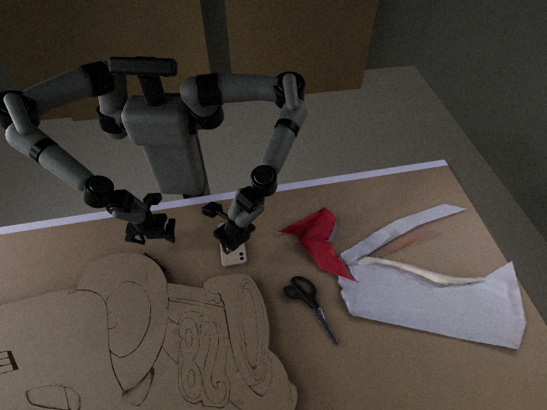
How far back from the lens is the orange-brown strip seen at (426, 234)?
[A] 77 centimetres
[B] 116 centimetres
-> [B]
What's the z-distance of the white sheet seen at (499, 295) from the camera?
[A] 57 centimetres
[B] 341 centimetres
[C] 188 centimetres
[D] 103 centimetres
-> [D]
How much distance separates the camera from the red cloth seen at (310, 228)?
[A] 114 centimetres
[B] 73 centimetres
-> [A]
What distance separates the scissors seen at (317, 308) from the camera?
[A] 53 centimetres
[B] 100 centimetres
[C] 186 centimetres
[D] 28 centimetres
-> [B]
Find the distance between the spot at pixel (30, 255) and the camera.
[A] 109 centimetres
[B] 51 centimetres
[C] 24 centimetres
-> [A]
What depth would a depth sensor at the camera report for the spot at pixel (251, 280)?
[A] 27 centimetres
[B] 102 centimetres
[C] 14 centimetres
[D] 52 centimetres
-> [B]
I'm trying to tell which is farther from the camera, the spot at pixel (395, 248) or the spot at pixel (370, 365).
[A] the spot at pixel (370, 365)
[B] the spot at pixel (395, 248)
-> [B]
